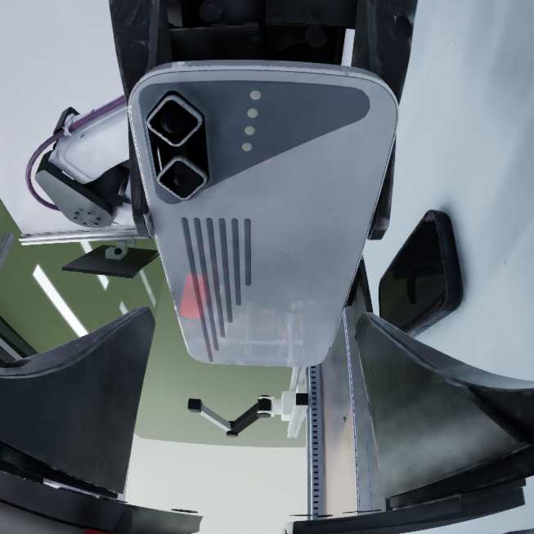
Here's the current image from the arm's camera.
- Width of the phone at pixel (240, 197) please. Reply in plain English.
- Somewhere near 70 millimeters.
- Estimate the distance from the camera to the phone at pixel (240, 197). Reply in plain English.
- Depth: 104 millimeters.
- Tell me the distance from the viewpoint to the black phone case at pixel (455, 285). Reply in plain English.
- I'd estimate 206 millimeters.
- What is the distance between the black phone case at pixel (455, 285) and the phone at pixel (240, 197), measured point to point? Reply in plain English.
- Roughly 166 millimeters.
